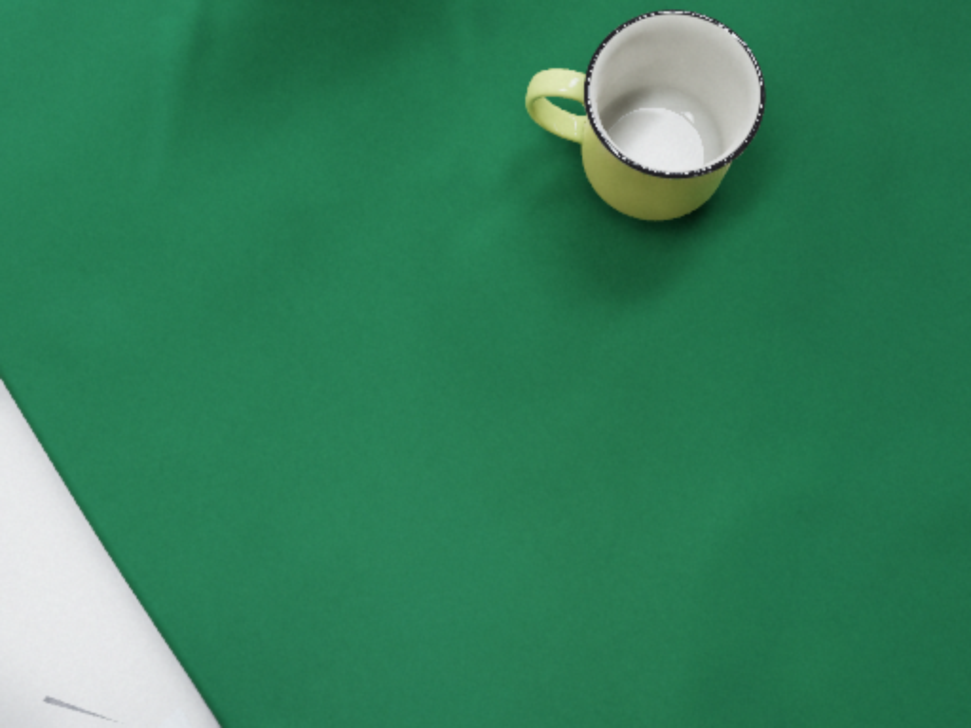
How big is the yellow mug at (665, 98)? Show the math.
Physical size ≈ 11.1 cm
Edge pixels: (584, 169), (739, 36)
Size in the image = sqrt((739 - 584)^2 + (169 - 36)^2) = 204 px
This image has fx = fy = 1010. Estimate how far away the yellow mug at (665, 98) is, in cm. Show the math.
Distance from the camera = focal length * physical size / size in the image = 1010 * 11.1 / 204 = 55.0 cm
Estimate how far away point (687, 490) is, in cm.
57.2
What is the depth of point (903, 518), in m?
0.564
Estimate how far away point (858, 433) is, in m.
0.577
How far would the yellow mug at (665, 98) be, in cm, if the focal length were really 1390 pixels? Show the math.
Distance from the camera = focal length * physical size / size in the image = 1390 * 11.1 / 204 = 75.6 cm
